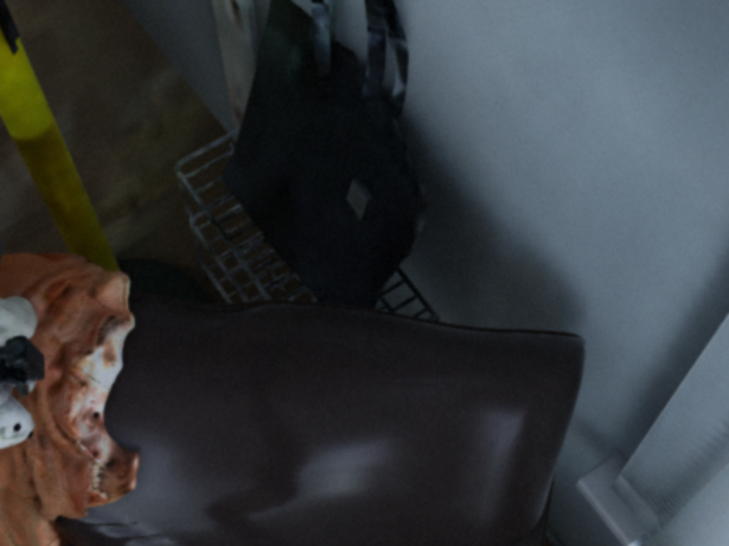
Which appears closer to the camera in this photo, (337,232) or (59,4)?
(337,232)

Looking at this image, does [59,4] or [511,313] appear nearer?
[511,313]

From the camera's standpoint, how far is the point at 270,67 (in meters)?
1.70

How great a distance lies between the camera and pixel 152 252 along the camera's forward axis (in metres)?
2.30

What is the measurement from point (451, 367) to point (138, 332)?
0.37 meters

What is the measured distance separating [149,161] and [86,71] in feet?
0.94

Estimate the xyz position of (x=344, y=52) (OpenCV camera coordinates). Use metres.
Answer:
(-0.028, -0.310, 1.570)

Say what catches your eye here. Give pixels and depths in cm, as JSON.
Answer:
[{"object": "dark tote bag", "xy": [324, 213], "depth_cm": 167.2}, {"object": "wire basket", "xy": [256, 282], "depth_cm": 181.2}]

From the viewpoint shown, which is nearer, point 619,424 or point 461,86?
point 461,86

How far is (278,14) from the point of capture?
1.68 metres

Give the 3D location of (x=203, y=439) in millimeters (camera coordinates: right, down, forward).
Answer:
(-186, 193, 1290)

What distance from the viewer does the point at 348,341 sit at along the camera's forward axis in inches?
50.61

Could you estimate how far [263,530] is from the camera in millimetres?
1315

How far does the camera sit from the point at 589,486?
1.52 m

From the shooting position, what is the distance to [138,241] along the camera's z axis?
230.8 cm

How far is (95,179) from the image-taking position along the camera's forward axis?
93.42 inches

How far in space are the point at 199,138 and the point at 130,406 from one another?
1228 millimetres

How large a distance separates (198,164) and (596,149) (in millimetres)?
1374
